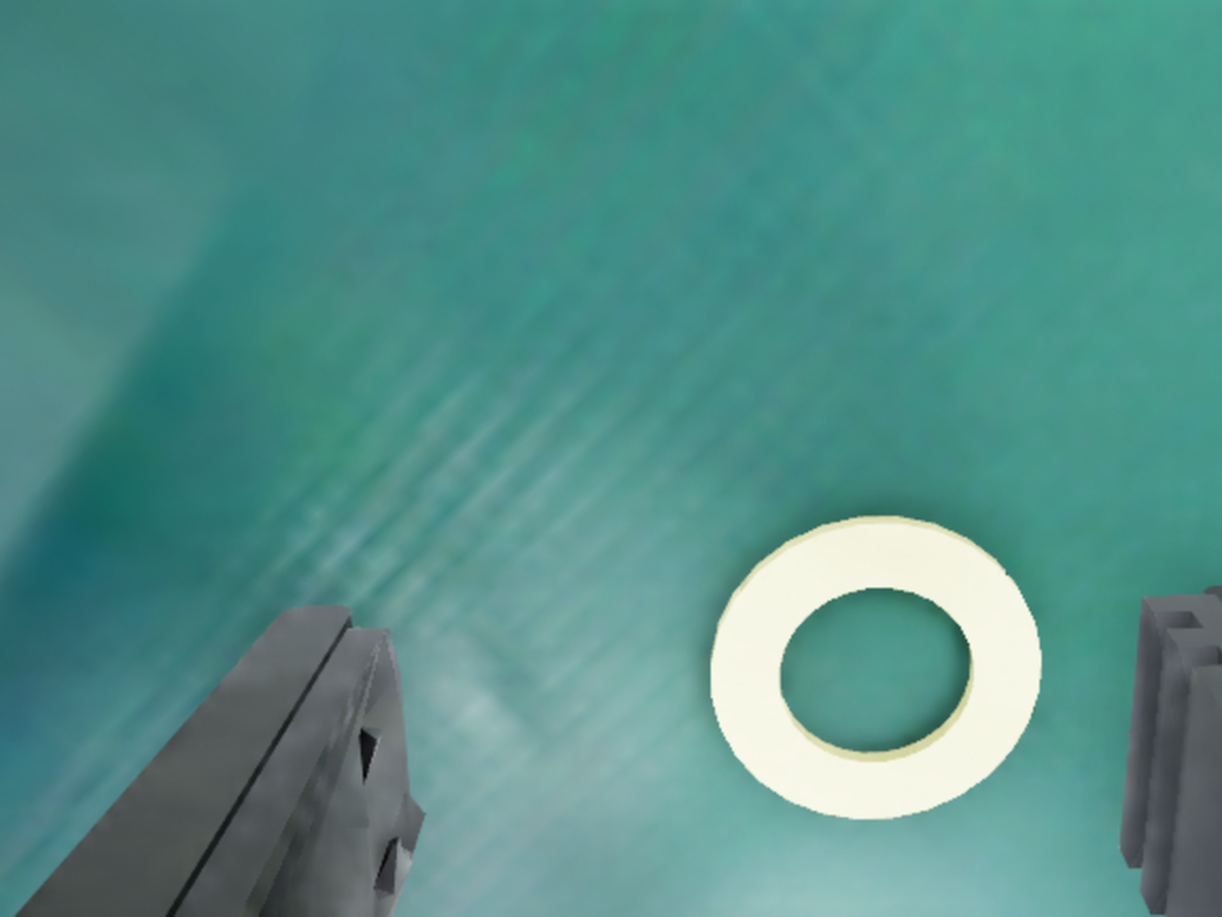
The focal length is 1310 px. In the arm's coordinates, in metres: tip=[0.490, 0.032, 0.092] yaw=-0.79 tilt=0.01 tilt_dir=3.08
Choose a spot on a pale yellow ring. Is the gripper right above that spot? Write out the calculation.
Pale yellow ring: at (959, 767)
Going straight down, the gripper lands at: (773, 590)
Offset right in the image ≈ 0.014 m
Offset up in the image ≈ -0.015 m
Image right, in the arm's axes = (cos(yaw), sin(yaw)) = (cos(-0.79), sin(-0.79)) = (0.704, -0.710)
Image up, in the arm's axes = (-sin(yaw), cos(yaw)) = (0.710, 0.704)
Move = offset right · image right + offset up · image up = 0.014 · (0.704, -0.710) + (-0.015) · (0.710, 0.704) = (-0.001, -0.020) m
New position = tip + move = (0.490, 0.032) + (-0.001, -0.020) = (0.489, 0.012) m
Distance to move = √((-0.001)² + (-0.020)²) = 0.02002 m
Lined up (within 0.02 m)? 0.02002 ≥ 0.02, so no
